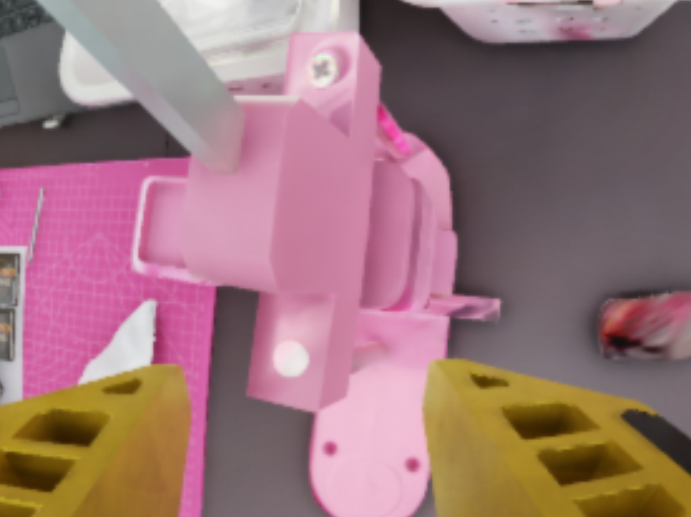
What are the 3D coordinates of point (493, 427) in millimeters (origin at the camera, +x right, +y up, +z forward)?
(19, -22, 69)

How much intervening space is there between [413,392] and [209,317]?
0.155m

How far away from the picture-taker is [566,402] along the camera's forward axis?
75 millimetres

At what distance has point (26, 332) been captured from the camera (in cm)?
45.2

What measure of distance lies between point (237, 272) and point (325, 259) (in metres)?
0.041

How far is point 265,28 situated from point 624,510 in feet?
0.996

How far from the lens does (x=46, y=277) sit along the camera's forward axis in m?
0.448

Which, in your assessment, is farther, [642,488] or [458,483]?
[458,483]

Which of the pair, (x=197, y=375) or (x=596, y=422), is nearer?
(x=596, y=422)

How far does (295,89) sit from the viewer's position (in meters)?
0.215

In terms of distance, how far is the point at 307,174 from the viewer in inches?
6.74

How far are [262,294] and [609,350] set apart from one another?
0.683 ft

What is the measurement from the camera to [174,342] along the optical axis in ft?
1.319

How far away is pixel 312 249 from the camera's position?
180mm

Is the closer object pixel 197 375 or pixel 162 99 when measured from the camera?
pixel 162 99

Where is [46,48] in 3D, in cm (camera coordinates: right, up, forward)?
(-26.0, 18.1, 42.2)

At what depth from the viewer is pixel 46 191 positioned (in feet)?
1.500
